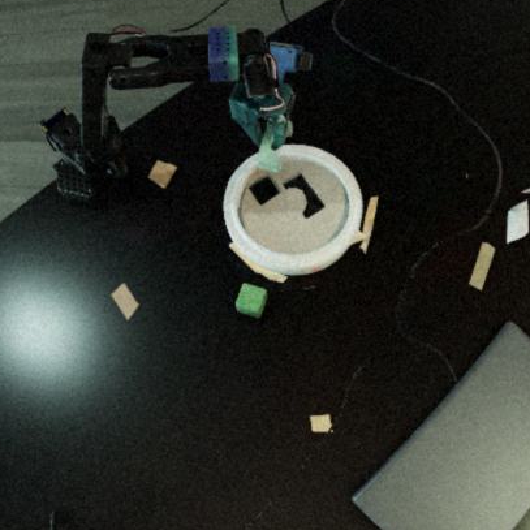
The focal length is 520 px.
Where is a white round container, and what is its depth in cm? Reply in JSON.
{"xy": [288, 216], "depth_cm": 64.8}
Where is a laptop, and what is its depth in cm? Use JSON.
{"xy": [522, 414], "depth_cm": 52.1}
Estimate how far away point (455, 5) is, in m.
0.812
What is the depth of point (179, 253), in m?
0.668
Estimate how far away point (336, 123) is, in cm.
72.6
